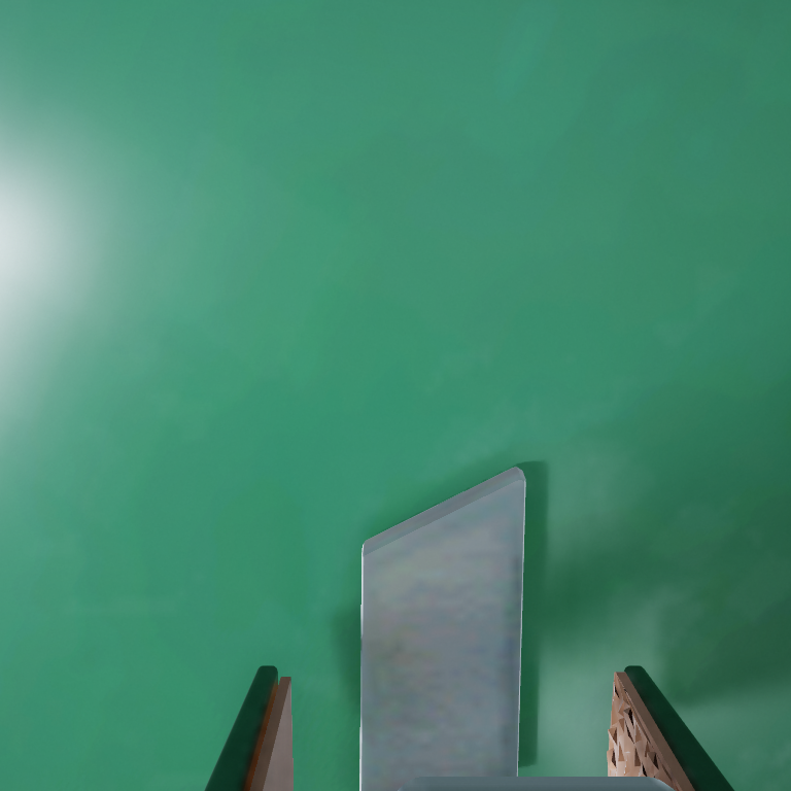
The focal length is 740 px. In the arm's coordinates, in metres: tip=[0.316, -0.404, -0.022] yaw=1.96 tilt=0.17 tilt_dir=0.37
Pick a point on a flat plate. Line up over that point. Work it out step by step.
Flat plate: pixel (419, 623)
Going straight down, the gripper lands at: (446, 692)
Error right in the image ≈ -0.006 m
Error up in the image ≈ 0.018 m
Image right, in the arm's axes = (cos(yaw), sin(yaw)) = (cos(1.96), sin(1.96)) = (-0.379, 0.925)
Image up, in the arm's axes = (-sin(yaw), cos(yaw)) = (-0.925, -0.379)
Move = error right × image right + error up × image up = -0.006 × (-0.379, 0.925) + 0.018 × (-0.925, -0.379) = (-0.014, -0.012) m
Target = tip + move = (0.316, -0.404) + (-0.014, -0.012) = (0.302, -0.416) m
Length of the move = √((-0.014)² + (-0.012)²) = 0.018 m
Lined up before moving (within 0.02 m)? 0.018 < 0.02, so yes
